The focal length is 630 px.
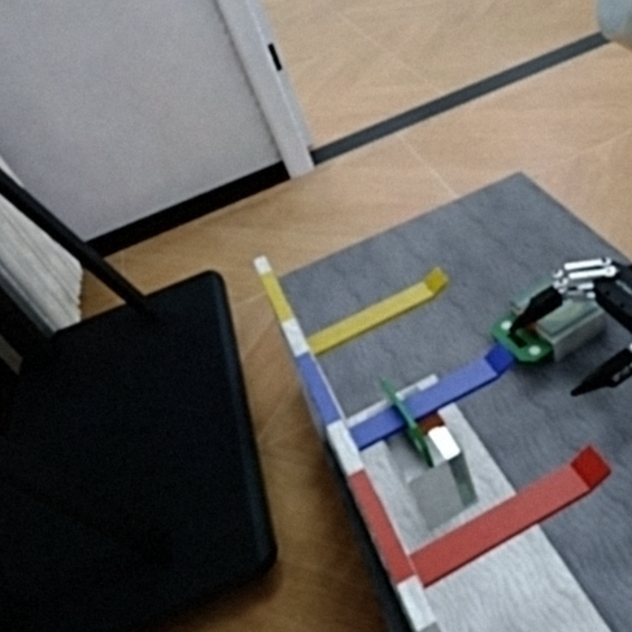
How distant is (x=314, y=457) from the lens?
104.0 centimetres

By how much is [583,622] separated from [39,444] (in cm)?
94.4

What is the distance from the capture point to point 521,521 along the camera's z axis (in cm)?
37.7

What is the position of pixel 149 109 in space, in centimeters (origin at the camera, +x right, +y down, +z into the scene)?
(-38.1, -49.6, 155.5)

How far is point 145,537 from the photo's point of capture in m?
0.868

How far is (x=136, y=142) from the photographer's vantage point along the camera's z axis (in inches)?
62.77

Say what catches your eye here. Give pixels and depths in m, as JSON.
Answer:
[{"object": "tv stand", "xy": [177, 486], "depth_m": 0.981}, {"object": "box", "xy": [444, 483], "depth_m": 0.473}, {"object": "display rack", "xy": [502, 615], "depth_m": 0.509}]

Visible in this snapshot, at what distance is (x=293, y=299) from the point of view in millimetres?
915

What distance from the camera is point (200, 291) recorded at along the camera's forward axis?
4.337 ft

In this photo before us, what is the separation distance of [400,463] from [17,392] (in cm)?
101.3

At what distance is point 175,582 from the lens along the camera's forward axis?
34.13 inches

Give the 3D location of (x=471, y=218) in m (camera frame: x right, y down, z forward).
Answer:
(0.238, -0.147, 0.912)

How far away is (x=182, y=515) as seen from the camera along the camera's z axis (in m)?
0.939
